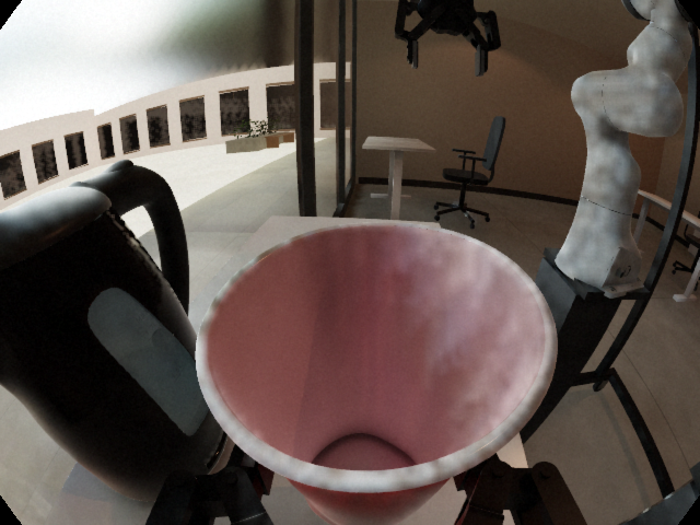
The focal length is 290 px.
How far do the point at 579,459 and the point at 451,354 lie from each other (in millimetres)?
1224

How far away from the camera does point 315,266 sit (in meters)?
0.116

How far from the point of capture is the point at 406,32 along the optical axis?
0.295m

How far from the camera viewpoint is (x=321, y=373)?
12.6cm

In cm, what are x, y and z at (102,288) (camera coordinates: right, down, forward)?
(-11.4, 1.2, 9.9)

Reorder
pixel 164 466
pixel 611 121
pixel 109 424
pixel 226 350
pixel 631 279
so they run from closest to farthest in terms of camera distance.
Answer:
pixel 226 350, pixel 109 424, pixel 164 466, pixel 611 121, pixel 631 279

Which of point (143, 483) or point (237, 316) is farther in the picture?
point (143, 483)

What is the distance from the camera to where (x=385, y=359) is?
129 mm

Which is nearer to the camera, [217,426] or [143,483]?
[143,483]

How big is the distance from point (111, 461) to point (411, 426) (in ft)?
0.580

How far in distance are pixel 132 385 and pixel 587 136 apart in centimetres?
64.2

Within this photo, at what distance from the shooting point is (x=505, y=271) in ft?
0.257

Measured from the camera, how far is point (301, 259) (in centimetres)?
11.2

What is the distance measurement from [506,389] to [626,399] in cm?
140.1

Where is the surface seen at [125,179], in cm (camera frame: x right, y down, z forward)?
(-15.5, -5.7, 15.2)

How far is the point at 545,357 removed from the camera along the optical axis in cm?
4.7

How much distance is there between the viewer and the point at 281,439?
95 mm

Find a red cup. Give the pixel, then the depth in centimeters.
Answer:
[387, 403], 13.6 centimeters
